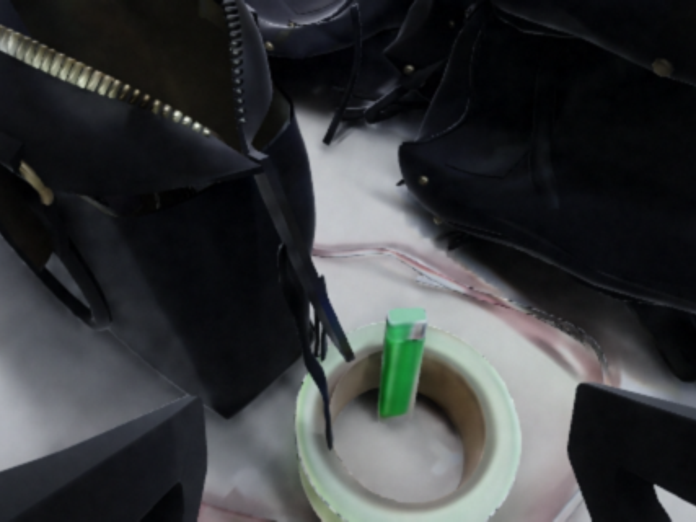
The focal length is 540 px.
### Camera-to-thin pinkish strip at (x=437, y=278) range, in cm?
37.7 centimetres

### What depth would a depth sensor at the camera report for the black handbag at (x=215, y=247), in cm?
20.4 centimetres

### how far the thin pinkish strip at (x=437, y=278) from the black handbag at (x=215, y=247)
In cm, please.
20.8 centimetres

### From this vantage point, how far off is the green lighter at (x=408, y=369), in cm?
28.6 centimetres

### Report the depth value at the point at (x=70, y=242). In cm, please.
22.9 centimetres

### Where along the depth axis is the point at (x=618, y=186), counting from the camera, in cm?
30.8 centimetres

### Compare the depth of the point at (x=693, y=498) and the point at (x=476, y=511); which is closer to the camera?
the point at (x=693, y=498)

